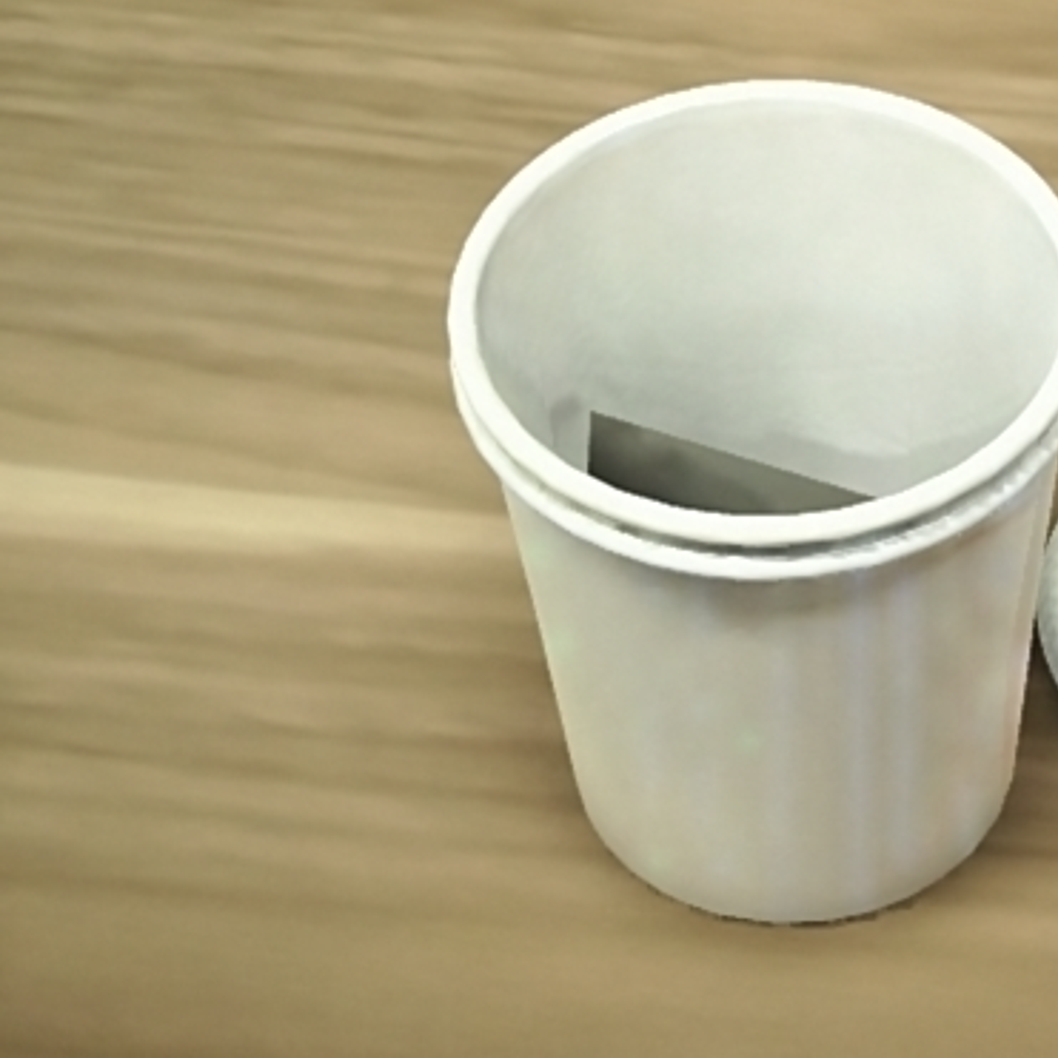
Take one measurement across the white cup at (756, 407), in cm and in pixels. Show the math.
Actual size ≈ 8.2 cm
Edge pixels: (659, 889), (822, 82)
Apparent size = sqrt((822 - 659)^2 + (889 - 82)^2) = 823 px
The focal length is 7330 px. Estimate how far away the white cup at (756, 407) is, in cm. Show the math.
Depth = focal length * actual size / apparent size = 7330 * 8.2 / 823 = 73.0 cm
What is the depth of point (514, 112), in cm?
81.2
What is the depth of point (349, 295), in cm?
79.1
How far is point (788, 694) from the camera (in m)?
0.697
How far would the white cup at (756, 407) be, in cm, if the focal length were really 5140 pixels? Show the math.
Depth = focal length * actual size / apparent size = 5140 * 8.2 / 823 = 51.2 cm
